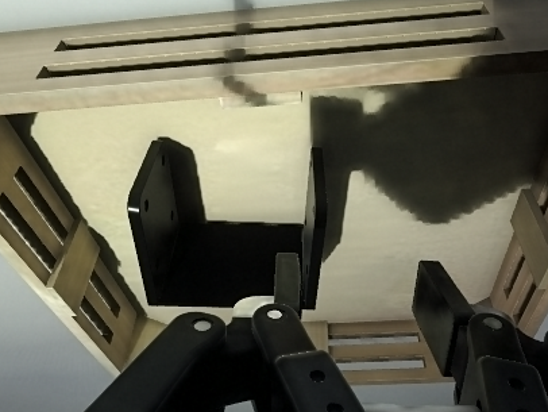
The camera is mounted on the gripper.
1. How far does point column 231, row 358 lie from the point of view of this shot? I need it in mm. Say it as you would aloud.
one hundred fifteen millimetres
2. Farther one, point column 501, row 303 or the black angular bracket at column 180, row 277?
point column 501, row 303
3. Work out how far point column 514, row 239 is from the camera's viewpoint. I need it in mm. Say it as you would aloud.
three hundred one millimetres
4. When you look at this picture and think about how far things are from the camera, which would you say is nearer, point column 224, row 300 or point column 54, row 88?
point column 54, row 88
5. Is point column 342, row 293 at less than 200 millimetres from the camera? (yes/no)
no
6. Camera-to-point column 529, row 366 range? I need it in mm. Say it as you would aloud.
ninety-nine millimetres
